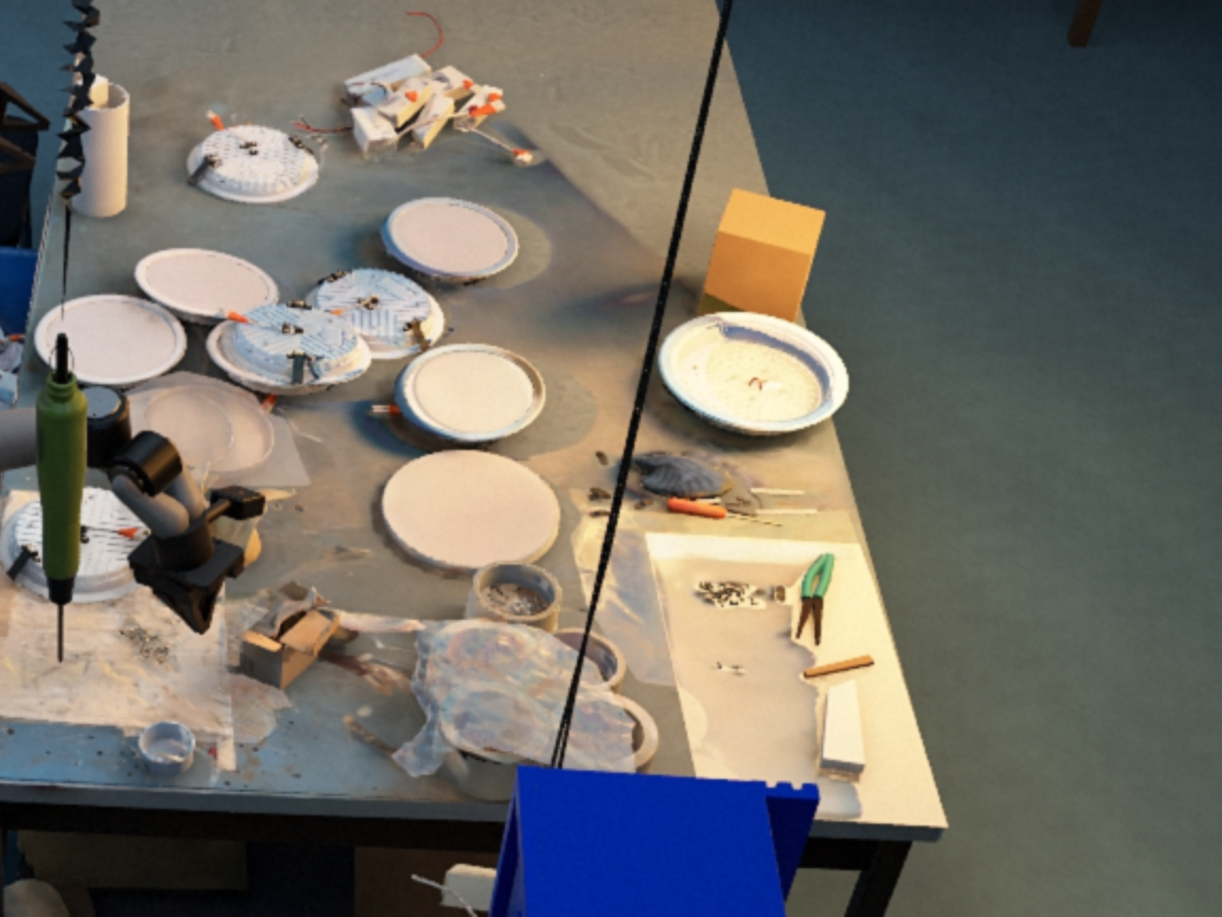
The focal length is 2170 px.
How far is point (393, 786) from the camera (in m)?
2.12
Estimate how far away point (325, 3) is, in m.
3.32
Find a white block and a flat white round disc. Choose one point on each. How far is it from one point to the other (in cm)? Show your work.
White block: pixel (843, 703), depth ≈ 224.8 cm
Flat white round disc: pixel (476, 523), depth ≈ 240.6 cm
Offset across the image ≈ 41.7 cm
Depth offset = 240.6 - 224.8 = 15.8 cm
Straight-line distance = sqrt(offset across the image^2 + depth offset^2) = sqrt(41.7^2 + 15.8^2) = 44.6 cm
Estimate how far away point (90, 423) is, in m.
2.06
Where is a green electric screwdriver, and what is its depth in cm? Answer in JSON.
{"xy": [51, 406], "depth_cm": 185.1}
